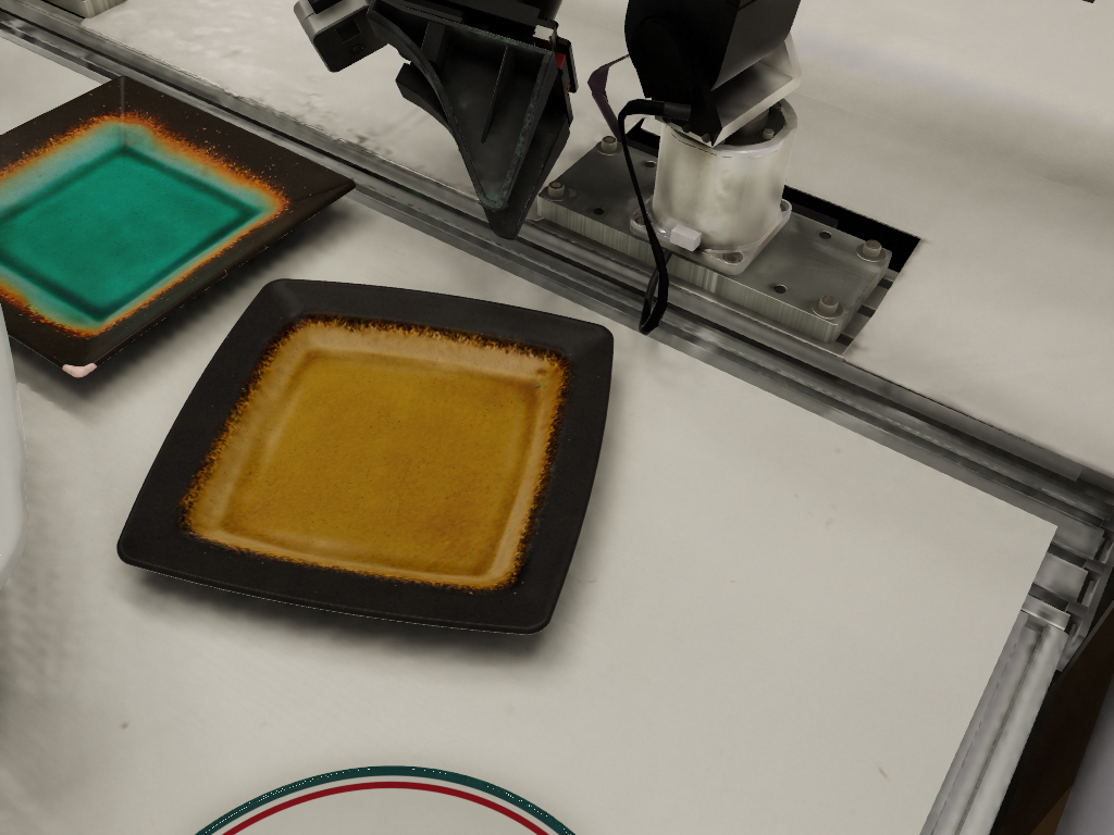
- the yellow brown square plate near 412,473 real width: 0.203 m.
- farther target (the green square plate near 137,203, the yellow brown square plate near 412,473): The green square plate.
